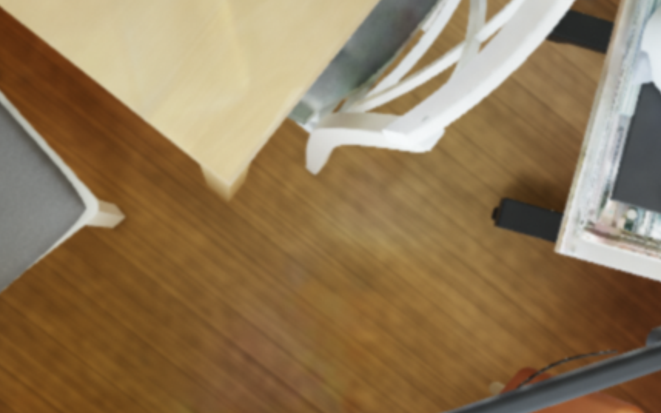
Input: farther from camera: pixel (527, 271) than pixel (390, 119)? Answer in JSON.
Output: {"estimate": true}
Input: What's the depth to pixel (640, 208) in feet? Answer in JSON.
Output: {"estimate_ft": 4.0}
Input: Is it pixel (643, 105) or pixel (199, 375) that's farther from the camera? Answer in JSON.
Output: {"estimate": "pixel (199, 375)"}
